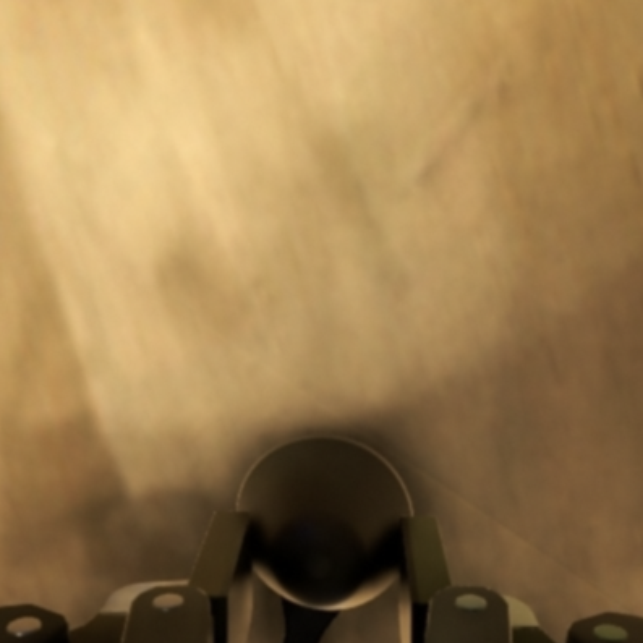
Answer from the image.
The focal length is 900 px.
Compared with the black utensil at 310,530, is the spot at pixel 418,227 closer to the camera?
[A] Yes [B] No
B

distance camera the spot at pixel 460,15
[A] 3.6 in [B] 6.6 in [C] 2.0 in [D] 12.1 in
B

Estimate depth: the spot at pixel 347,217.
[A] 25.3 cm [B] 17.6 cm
B

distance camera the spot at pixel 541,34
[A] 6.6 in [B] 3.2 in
A

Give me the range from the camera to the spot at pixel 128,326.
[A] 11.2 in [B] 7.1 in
B

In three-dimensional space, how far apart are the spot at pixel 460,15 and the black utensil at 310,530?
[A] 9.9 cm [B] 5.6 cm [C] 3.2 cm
A

